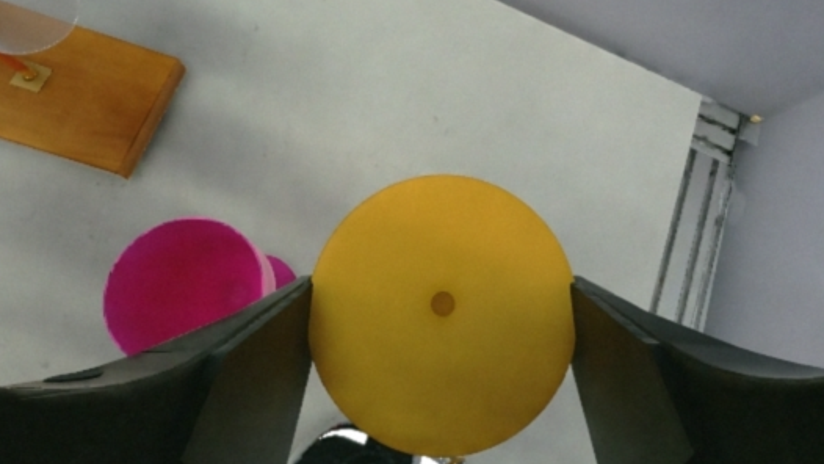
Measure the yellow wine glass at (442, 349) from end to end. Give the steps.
True size ≈ 7.5 cm
Endpoints: (442, 174), (442, 457)
Size in the image = 457 − 174 = 283 px
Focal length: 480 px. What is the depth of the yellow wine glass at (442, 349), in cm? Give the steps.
Distance from the camera = focal length × true size ÷ size in the image = 480 × 7.5 ÷ 283 = 12.7 cm
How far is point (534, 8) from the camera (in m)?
0.56
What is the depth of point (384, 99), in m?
0.50
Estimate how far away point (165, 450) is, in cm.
7.0
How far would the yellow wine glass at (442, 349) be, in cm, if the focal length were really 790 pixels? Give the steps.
Distance from the camera = focal length × true size ÷ size in the image = 790 × 7.5 ÷ 283 = 20.9 cm
